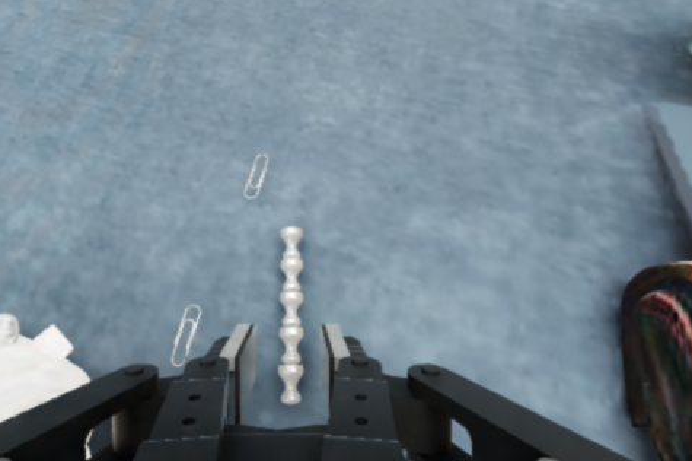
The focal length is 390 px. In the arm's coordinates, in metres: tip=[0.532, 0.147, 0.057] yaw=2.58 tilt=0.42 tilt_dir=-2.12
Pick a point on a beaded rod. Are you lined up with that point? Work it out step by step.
Beaded rod: at (289, 372)
Where the gripper would land: (290, 358)
Error right in the image: about 0.000 m
Error up in the image: about -0.006 m
Image right, in the arm's axes = (cos(yaw), sin(yaw)) = (cos(2.58), sin(2.58)) = (-0.846, 0.533)
Image up, in the arm's axes = (-sin(yaw), cos(yaw)) = (-0.533, -0.846)
Move = error right * image right + error up * image up = 0.000 * (-0.846, 0.533) + (-0.006) * (-0.533, -0.846) = (0.003, 0.005) m
Goal = tip + move = (0.532, 0.147) + (0.003, 0.005) = (0.535, 0.152) m
Length of the move = sqrt(0.003^2 + 0.005^2) = 0.006 m
Lined up (within 0.02 m)? 0.006 < 0.02, so yes
